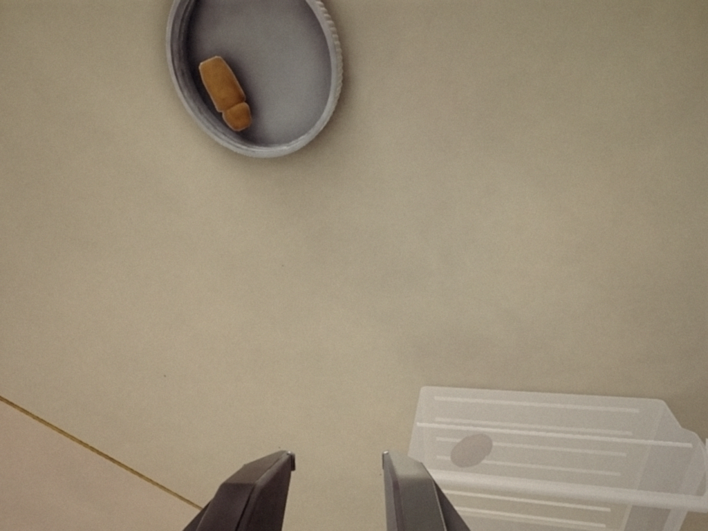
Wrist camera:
Not the pixel distance, the real one: how far is the spot at pixel 20,267 from the spot at pixel 255,311 (cm)? Roughly is fine. Tell me briefly.
I get 11 cm.

Measure how far the spot at pixel 585,349 and the spot at pixel 442,2 are from each other. I need it in cm. Roughly is fine. Tell me briefly.
roughly 12 cm

Give me the direct distance from the spot at pixel 130,273 to the spot at pixel 697,372. I need it in cm. Roughly is fine. Tell me briefly.
~22 cm

camera to the spot at pixel 442,2 distance pls
I need it in cm. Roughly is fine. Tell me briefly.
Approximately 11 cm.

Range to the spot at pixel 255,311 (cm)? Roughly is fine. Tell me briefly.
About 18 cm.

How far into the scene is the spot at pixel 585,349, counting from the camera (cm)? Roughly is fine. Tell me briefly.
Roughly 15 cm from the viewpoint.

Is the spot at pixel 697,372 more remote from the camera than the spot at pixel 130,273?
no

